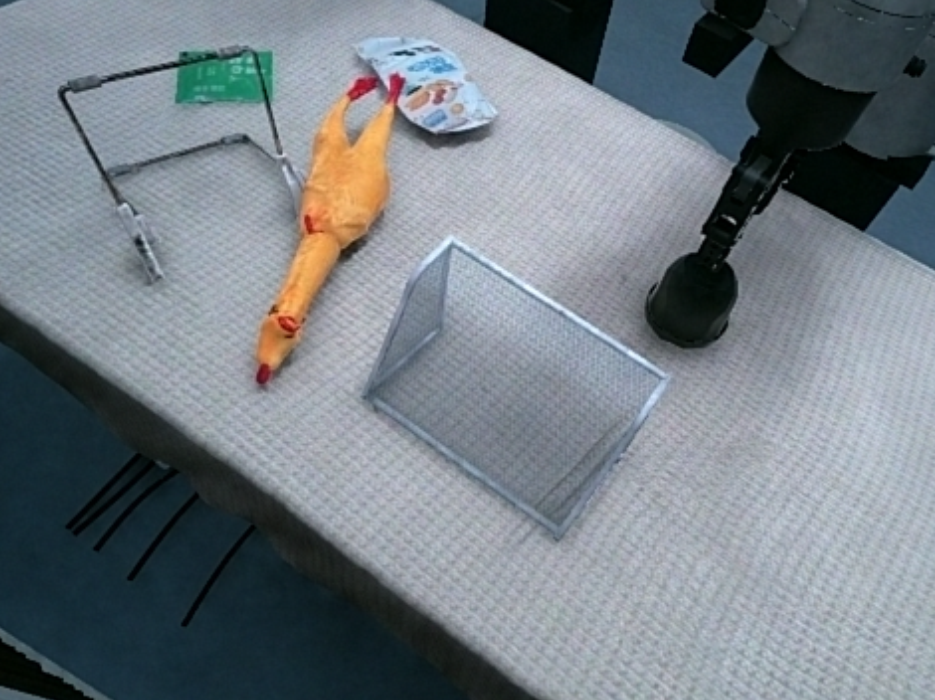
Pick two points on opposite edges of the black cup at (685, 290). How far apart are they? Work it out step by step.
Physical size ≈ 7.1 cm
Edge pixels: (661, 276), (729, 315)
Size in pixels = √((729 - 661)² + (315 - 276)²) = 78 px
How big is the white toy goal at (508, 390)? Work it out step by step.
Physical size ≈ 19.8 cm
Edge pixels: (393, 317), (618, 461)
Size in pixels = √((618 - 393)² + (461 - 317)²) = 267 px
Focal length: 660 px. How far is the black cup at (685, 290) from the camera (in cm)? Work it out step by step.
Distance = focal length · physical size / size in pixels = 660 · 7.1 / 78 = 60.1 cm
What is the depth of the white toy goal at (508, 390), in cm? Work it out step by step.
Distance = focal length · physical size / size in pixels = 660 · 19.8 / 267 = 48.9 cm
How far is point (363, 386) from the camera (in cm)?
55.4
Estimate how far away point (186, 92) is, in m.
0.701
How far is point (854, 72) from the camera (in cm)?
38.0
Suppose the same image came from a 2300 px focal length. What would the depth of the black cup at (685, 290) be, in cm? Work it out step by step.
Distance = focal length · physical size / size in pixels = 2300 · 7.1 / 78 = 209.4 cm
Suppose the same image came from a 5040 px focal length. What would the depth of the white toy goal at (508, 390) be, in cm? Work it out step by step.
Distance = focal length · physical size / size in pixels = 5040 · 19.8 / 267 = 373.8 cm
